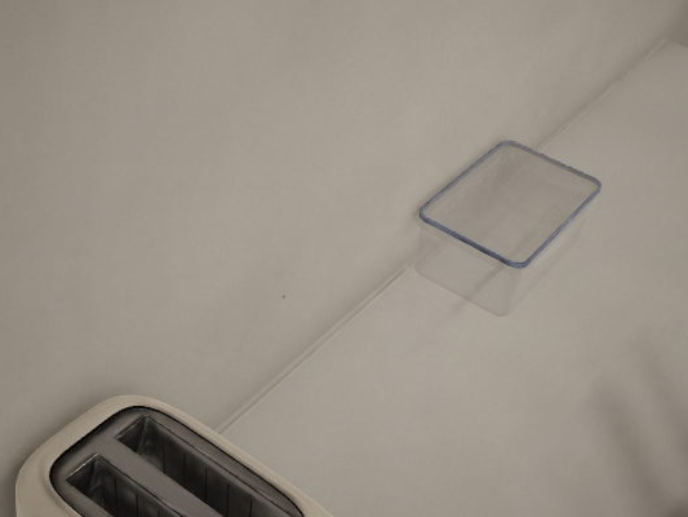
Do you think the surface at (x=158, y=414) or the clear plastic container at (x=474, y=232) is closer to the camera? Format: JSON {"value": "surface at (x=158, y=414)"}
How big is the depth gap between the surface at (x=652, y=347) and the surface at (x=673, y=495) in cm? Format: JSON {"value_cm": 14.2}
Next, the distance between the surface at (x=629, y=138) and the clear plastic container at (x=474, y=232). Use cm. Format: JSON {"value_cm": 43.4}
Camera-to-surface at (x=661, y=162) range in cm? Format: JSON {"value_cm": 123.0}
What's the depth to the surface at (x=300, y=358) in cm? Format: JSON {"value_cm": 88.5}
